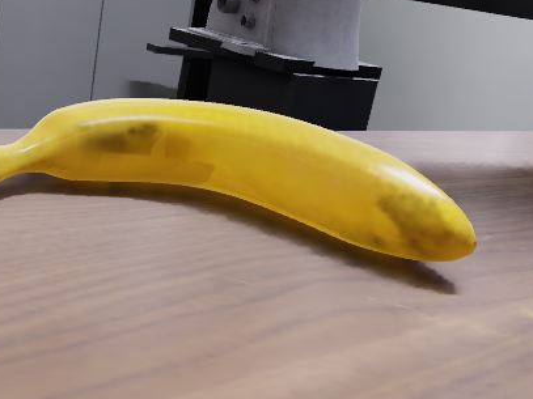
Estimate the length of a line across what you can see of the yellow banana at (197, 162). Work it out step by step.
Real size ≈ 14.8 cm
Edge pixels: (23, 136), (455, 202)
Size in pixels = sqrt((455 - 23)^2 + (202 - 136)^2) = 437 px
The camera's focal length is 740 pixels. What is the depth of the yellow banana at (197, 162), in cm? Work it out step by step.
Depth = focal length * real size / size in pixels = 740 * 14.8 / 437 = 25.1 cm
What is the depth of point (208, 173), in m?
0.28
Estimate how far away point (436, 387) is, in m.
0.17
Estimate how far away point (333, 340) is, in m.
0.19
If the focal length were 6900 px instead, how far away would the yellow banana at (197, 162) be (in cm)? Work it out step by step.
Depth = focal length * real size / size in pixels = 6900 * 14.8 / 437 = 233.7 cm
